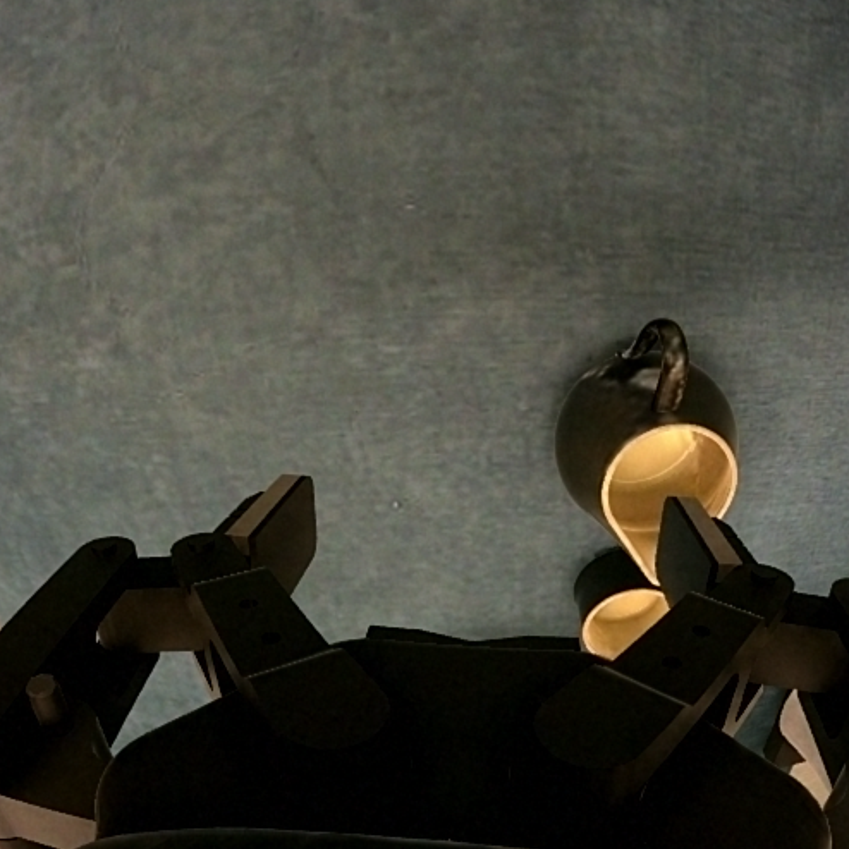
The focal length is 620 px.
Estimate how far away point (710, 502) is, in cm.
28.7
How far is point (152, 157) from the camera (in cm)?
24.4
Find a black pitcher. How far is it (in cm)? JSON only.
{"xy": [671, 440], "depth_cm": 32.1}
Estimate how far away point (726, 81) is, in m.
0.247
